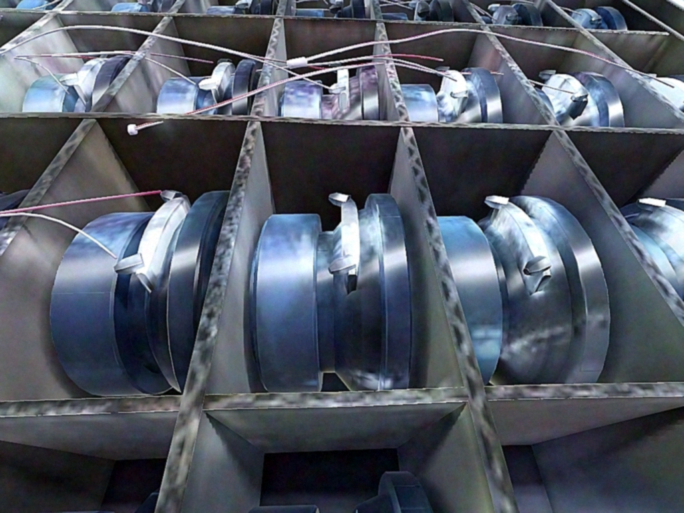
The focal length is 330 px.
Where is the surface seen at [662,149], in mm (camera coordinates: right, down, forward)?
(96, -32, 98)

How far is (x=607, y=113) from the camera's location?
4.37 inches

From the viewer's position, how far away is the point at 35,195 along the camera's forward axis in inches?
2.75

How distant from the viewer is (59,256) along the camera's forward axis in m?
0.075

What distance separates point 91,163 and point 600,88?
0.161 metres

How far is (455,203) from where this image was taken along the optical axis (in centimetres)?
11.6

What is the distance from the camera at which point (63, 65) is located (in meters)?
0.127

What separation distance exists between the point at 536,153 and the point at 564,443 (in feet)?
0.267

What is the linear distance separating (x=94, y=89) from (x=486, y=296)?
5.08 inches

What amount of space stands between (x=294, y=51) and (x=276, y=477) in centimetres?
15.7

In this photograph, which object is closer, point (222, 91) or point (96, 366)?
point (96, 366)

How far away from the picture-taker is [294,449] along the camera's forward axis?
3.66 inches

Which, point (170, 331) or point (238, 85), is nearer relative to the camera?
point (170, 331)

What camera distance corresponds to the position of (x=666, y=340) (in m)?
0.061

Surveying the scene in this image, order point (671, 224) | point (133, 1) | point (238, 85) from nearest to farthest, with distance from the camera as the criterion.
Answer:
point (671, 224) → point (238, 85) → point (133, 1)

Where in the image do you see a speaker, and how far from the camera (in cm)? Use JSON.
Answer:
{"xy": [330, 314], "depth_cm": 7.5}

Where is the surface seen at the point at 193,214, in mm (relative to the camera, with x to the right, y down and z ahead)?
(-32, -9, 71)

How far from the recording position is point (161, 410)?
0.047 metres
